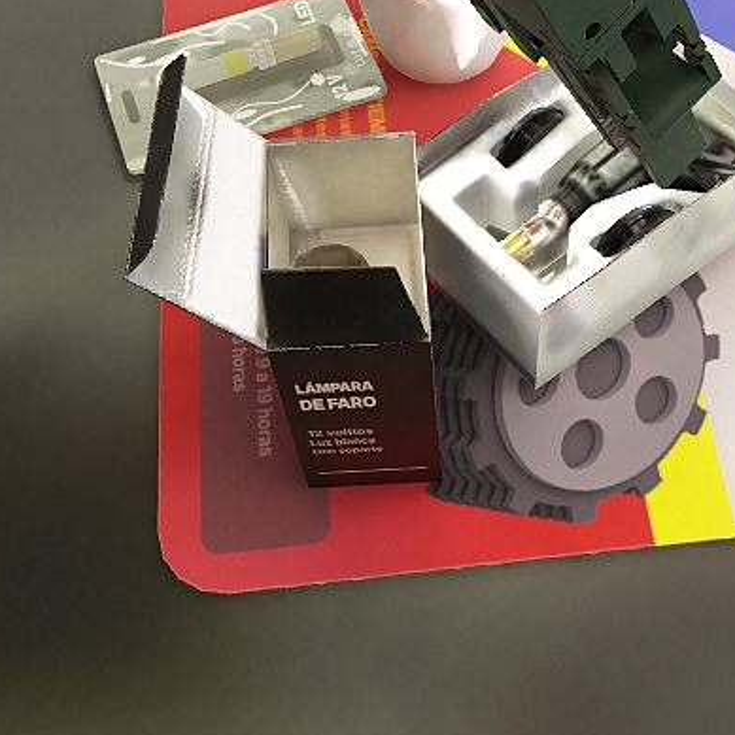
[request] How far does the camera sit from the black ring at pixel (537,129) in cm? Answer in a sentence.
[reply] The camera's distance to the black ring at pixel (537,129) comes out to 52.8 centimetres.
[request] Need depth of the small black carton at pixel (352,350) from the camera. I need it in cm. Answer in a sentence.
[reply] From the viewpoint of this photo, the small black carton at pixel (352,350) is 41.4 centimetres away.
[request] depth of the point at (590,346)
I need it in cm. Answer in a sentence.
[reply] The range from the camera to the point at (590,346) is 52.6 centimetres.
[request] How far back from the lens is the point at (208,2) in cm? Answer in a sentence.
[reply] Along the camera's viewing axis, the point at (208,2) is 65.7 centimetres out.
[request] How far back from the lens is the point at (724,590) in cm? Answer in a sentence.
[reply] The camera sees the point at (724,590) at a depth of 47.2 centimetres.
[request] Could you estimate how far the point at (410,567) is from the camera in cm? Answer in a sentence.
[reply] Along the camera's viewing axis, the point at (410,567) is 48.6 centimetres out.
